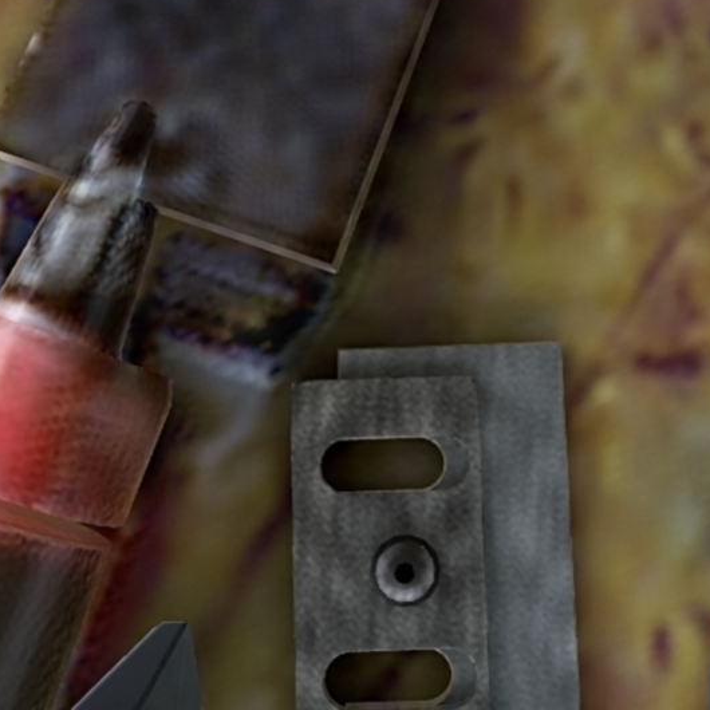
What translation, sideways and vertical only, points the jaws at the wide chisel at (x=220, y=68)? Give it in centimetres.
2.8 cm left and 5.0 cm up should do it.
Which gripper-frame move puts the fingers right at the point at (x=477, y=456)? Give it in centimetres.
0.4 cm right, 0.5 cm up and 2.9 cm forward to get there.
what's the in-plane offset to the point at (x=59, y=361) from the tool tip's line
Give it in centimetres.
I'd say 4.3 cm left and 2.5 cm up.
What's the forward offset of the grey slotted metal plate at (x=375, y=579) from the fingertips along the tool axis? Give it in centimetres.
The grey slotted metal plate at (x=375, y=579): 2.1 cm.
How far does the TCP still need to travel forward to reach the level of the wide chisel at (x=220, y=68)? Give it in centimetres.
4.8 cm from the fingertips.
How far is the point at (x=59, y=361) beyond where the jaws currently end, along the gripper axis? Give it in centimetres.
About 1.9 cm along the axis.
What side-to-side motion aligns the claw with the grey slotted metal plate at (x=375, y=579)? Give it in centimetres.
My estimate is 0.9 cm left.
